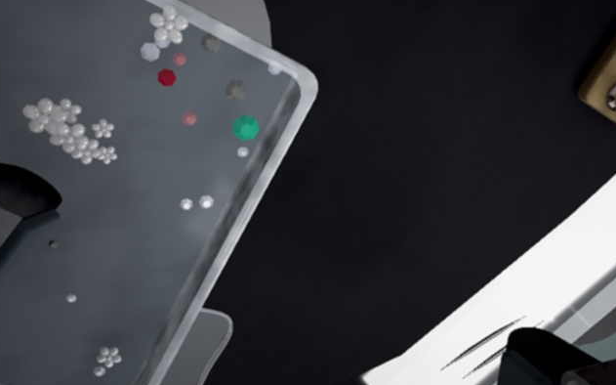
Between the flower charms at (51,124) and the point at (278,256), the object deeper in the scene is the point at (278,256).
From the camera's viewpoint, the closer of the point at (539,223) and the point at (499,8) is the point at (499,8).
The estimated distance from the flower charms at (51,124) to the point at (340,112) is 0.071 m.
